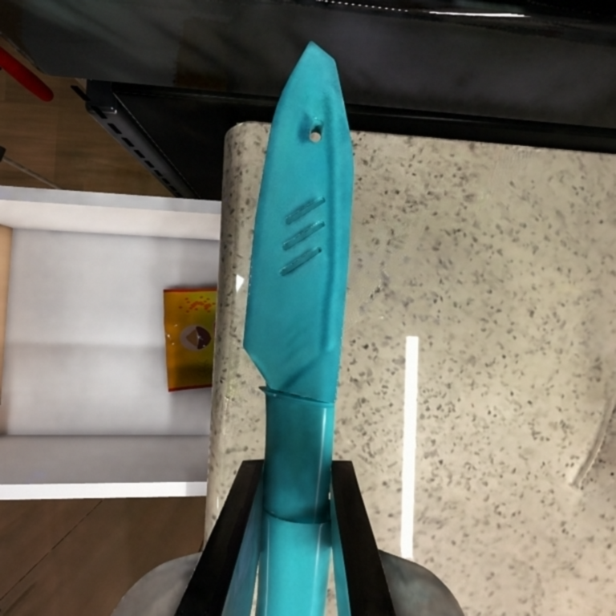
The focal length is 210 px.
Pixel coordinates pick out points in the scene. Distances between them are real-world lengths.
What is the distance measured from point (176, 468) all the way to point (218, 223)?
0.776 feet

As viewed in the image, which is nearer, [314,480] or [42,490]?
[314,480]

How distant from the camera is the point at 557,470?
15.2 cm

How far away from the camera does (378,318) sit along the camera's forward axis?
0.15 meters

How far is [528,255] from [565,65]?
0.331ft

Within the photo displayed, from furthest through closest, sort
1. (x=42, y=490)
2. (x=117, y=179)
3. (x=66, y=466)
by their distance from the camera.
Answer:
1. (x=117, y=179)
2. (x=66, y=466)
3. (x=42, y=490)

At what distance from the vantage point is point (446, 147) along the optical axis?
153 millimetres

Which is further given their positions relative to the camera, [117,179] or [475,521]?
[117,179]

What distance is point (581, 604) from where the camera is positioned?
0.493 feet

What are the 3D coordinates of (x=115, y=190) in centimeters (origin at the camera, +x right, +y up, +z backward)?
(-85.5, 52.1, -95.1)

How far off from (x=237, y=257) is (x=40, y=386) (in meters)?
0.30

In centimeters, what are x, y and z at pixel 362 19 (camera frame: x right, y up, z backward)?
(2.4, 12.8, -9.5)

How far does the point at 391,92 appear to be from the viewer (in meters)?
0.13

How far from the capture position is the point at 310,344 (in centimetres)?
6.4

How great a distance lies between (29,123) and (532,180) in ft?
5.70

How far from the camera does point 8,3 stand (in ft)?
0.31

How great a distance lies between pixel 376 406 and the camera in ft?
0.47

